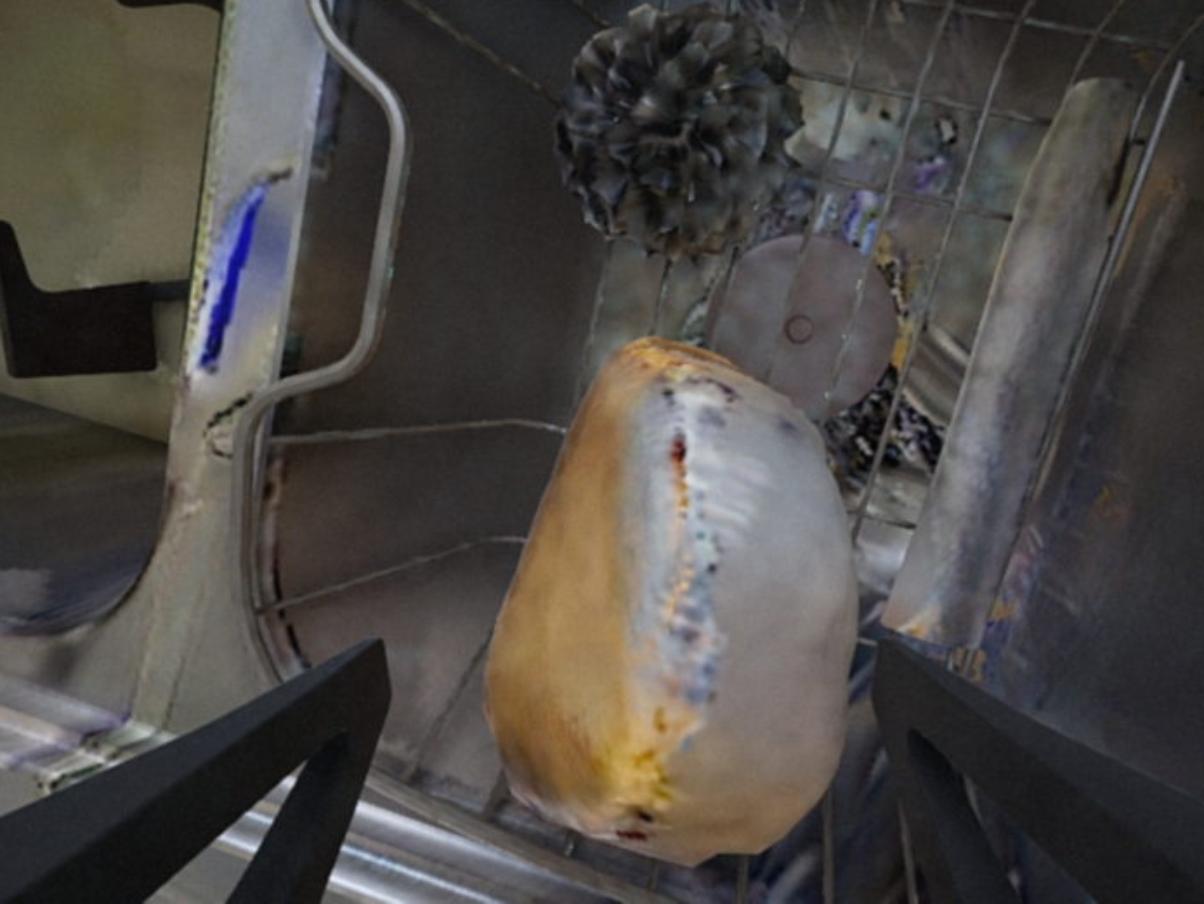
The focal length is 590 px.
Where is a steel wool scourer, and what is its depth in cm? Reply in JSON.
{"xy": [698, 153], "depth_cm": 17.9}
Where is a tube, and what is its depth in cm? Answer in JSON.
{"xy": [981, 445], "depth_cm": 19.8}
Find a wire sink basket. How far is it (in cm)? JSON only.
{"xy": [1149, 150], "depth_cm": 19.4}
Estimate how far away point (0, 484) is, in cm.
24.8
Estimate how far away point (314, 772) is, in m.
0.091
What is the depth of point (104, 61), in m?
0.292
